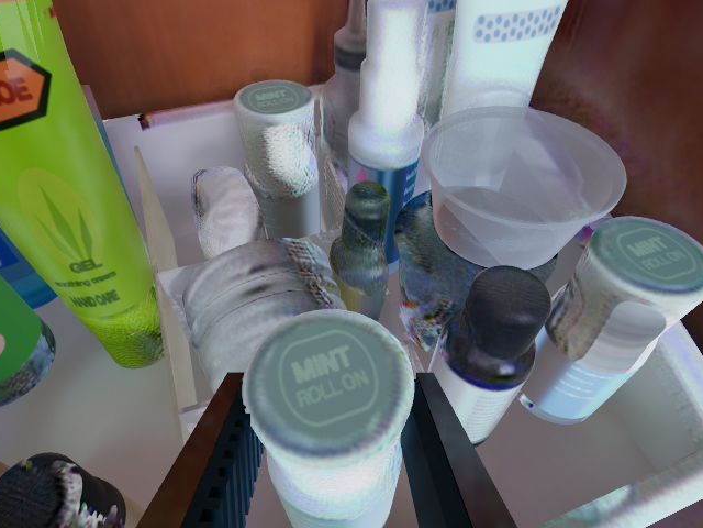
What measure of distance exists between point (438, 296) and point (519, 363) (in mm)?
37

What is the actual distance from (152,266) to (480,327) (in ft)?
0.37

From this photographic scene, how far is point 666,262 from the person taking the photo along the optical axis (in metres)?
0.12

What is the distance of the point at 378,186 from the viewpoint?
0.468ft

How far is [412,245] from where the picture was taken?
0.16 metres

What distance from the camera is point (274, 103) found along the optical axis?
0.17 m

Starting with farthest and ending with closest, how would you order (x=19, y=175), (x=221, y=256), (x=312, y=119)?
(x=312, y=119) > (x=221, y=256) > (x=19, y=175)

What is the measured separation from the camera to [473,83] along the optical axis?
0.516 feet

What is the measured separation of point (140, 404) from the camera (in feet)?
0.55

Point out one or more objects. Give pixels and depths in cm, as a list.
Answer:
- small bottle [361, 275]: 15.3 cm
- black capped white bottle [479, 348]: 12.0 cm

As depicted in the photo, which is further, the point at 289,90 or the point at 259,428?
the point at 289,90

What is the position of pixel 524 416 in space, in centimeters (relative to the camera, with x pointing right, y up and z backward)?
(6.5, -5.8, -17.1)

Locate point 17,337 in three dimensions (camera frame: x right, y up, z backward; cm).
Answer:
(-12.1, -2.6, -15.6)

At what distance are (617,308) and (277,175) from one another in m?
0.13

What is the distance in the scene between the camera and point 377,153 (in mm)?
161

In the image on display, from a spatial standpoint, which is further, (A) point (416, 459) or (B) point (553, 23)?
(B) point (553, 23)

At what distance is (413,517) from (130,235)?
0.427ft

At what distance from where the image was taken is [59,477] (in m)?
0.10
